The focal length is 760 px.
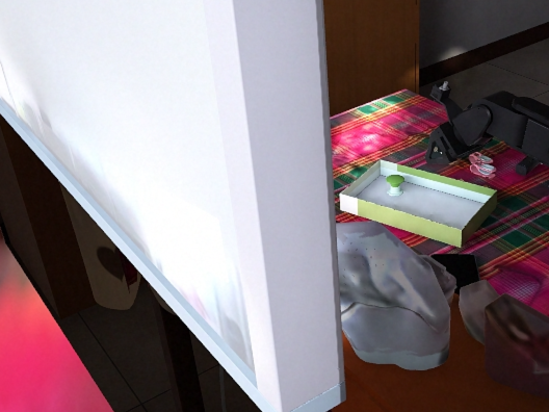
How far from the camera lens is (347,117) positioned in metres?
1.799

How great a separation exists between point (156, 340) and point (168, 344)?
2.111 ft

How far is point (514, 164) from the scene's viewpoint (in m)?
1.546

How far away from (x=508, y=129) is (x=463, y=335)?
1.866ft

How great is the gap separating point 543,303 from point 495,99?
0.353m

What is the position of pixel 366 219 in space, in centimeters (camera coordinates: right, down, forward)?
(17.2, 2.4, 142.9)

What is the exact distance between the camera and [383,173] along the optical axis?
154.9cm

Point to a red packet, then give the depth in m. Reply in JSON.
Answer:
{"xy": [517, 337], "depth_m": 0.695}

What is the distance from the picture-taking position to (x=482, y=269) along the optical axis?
1.270 metres

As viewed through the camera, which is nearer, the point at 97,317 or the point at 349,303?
the point at 349,303

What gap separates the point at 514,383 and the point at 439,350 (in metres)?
0.077

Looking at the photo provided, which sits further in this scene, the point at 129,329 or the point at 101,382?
the point at 129,329

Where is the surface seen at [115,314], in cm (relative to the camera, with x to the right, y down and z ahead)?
(-50.5, 34.6, 244.4)

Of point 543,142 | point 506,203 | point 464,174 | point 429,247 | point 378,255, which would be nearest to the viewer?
point 378,255

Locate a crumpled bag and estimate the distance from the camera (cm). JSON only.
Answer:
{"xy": [385, 299], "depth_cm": 74.4}

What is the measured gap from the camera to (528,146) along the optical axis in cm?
125.3

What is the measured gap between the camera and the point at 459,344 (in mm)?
799

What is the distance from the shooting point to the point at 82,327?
7.896ft

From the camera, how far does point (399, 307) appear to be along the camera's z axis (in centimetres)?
74.6
